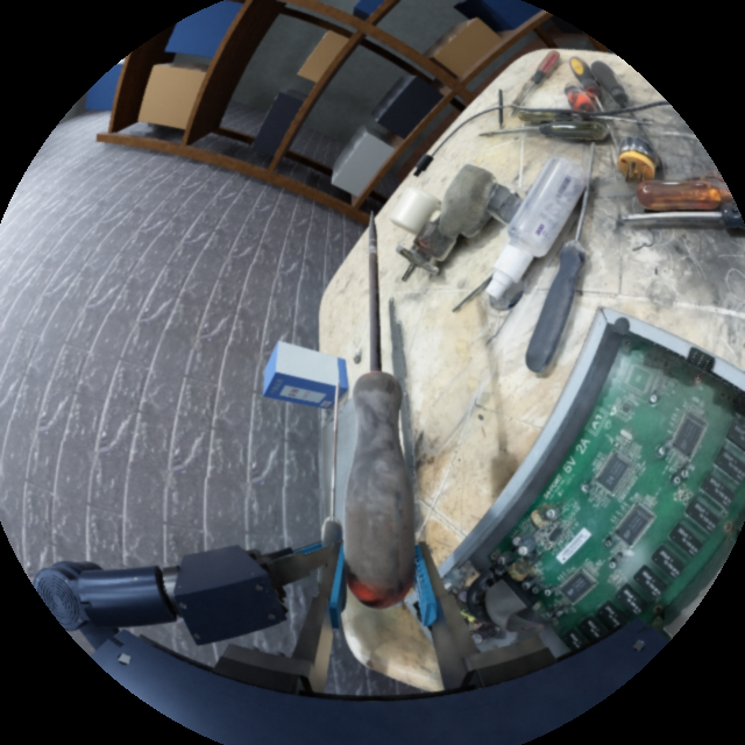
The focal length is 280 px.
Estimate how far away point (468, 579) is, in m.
0.180
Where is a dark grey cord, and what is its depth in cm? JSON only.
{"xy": [423, 165], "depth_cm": 40.2}
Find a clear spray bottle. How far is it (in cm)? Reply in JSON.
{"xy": [547, 213], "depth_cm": 17.1}
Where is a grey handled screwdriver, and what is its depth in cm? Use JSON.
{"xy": [550, 328], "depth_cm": 17.6}
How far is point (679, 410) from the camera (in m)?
0.091
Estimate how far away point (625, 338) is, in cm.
13.1
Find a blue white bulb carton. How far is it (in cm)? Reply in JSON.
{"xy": [312, 370], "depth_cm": 43.1}
